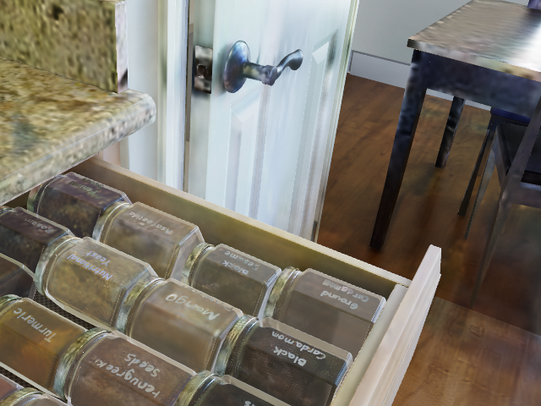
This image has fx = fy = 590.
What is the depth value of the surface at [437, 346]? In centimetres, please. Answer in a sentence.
The camera sees the surface at [437, 346] at a depth of 169.6cm.

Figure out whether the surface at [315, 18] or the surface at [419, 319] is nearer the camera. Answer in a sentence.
The surface at [419, 319] and the surface at [315, 18] differ in depth, and the closer of them is the surface at [419, 319].

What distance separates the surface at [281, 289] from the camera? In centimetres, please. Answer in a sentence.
The range from the camera to the surface at [281, 289] is 55.4cm.

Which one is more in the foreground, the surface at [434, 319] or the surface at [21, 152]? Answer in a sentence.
Checking the surface at [434, 319] against the surface at [21, 152], the one with less depth is the surface at [21, 152].

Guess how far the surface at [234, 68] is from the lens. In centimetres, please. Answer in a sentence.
From the viewpoint of this photo, the surface at [234, 68] is 78.2cm away.

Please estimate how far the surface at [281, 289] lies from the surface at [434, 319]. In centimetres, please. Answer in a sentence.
The segment joining the surface at [281, 289] and the surface at [434, 319] has a length of 135.8cm.

